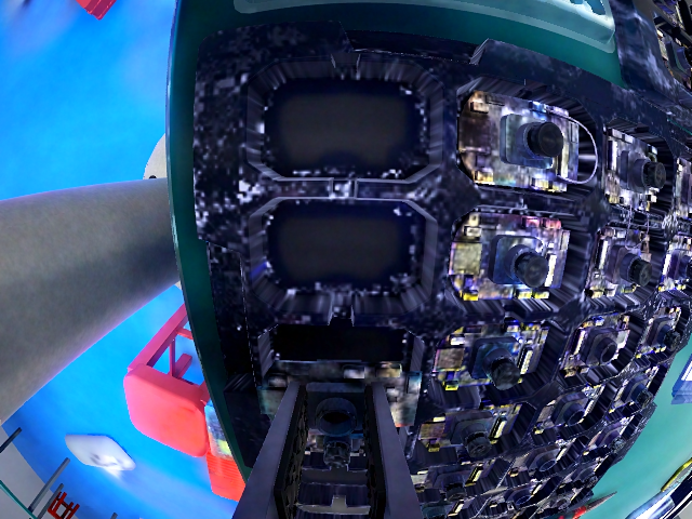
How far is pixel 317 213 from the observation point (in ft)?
0.419

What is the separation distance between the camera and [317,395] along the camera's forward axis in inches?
4.21

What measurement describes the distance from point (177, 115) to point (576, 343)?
245 mm

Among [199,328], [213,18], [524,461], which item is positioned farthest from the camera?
[524,461]

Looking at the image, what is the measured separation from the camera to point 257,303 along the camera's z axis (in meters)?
0.122

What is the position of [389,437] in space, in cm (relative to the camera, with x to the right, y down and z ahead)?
(1.2, 5.0, 7.5)

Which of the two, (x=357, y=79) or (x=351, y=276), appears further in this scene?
(x=351, y=276)

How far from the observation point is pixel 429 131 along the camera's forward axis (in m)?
0.116

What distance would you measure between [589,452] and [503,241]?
0.248 metres

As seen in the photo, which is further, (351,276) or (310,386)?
(351,276)

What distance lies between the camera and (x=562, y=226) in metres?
0.127

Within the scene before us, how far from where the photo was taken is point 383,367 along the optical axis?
0.356 ft

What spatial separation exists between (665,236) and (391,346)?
7.23 inches

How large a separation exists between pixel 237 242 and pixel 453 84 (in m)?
0.104

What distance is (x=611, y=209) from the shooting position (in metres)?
0.107

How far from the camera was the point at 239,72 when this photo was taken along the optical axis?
9.6cm

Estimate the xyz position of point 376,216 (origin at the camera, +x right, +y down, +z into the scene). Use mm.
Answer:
(13, -18, 128)
